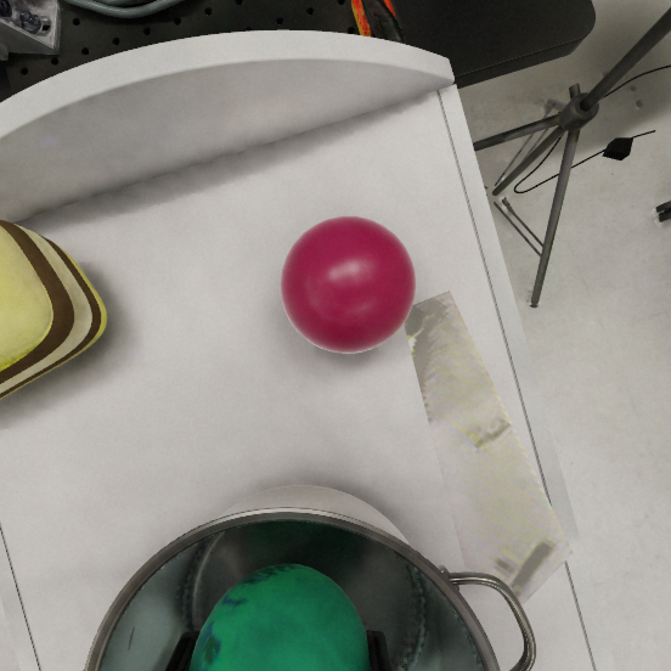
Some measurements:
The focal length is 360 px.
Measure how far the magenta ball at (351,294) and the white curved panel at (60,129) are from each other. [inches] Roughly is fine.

It's about 5 inches.

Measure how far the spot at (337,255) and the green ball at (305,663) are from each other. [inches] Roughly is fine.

It's about 4 inches.

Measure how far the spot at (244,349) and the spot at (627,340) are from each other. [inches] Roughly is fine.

It's about 47 inches.

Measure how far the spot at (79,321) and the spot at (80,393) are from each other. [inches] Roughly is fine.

It's about 2 inches.

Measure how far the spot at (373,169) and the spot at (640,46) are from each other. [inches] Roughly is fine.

It's about 26 inches.

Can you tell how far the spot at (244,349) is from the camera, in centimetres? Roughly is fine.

16 centimetres.

